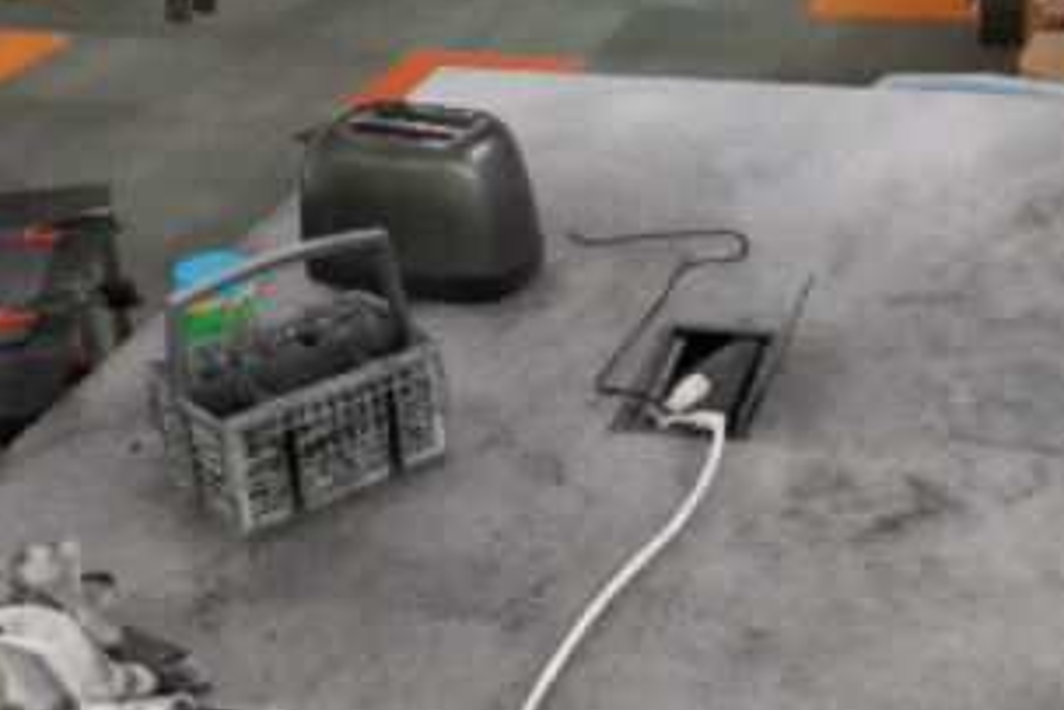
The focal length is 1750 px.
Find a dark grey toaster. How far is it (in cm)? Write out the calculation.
Location: (477, 222)
Opposite edges: (301, 202), (534, 202)
Apparent span = 534 − 301 = 233 px
Real span ≈ 26.0 cm
Distance = focal length × real span / apparent span = 1750 × 26.0 / 233 = 195.3 cm
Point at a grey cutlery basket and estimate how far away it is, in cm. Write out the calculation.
Location: (267, 414)
Opposite edges: (161, 434), (419, 324)
Apparent span = √((419 − 161)² + (434 − 324)²) = 280 px
Real span ≈ 24.6 cm
Distance = focal length × real span / apparent span = 1750 × 24.6 / 280 = 153.8 cm
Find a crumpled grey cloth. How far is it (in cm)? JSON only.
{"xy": [64, 704], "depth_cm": 119.2}
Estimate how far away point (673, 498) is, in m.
1.564
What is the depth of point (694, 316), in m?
1.894
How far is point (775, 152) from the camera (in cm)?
233.8
